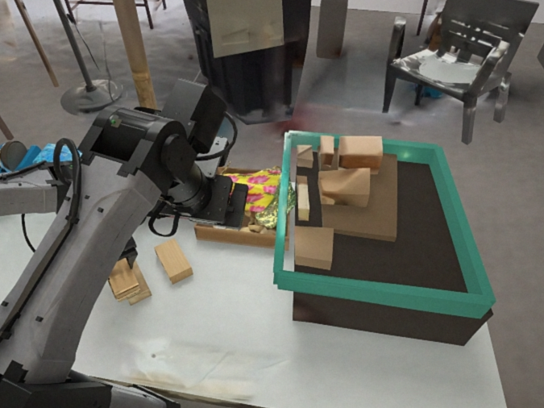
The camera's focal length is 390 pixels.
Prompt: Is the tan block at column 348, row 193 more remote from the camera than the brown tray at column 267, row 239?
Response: No.

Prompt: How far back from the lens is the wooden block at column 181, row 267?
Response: 869 mm.

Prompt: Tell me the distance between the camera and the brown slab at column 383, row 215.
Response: 796 mm.

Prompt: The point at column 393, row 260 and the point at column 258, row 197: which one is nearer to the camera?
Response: The point at column 393, row 260.

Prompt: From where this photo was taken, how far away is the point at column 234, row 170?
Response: 1072 mm.

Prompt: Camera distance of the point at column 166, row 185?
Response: 379 mm.

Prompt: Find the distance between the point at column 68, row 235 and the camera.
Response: 314 mm.

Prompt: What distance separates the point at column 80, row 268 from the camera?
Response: 311 mm.

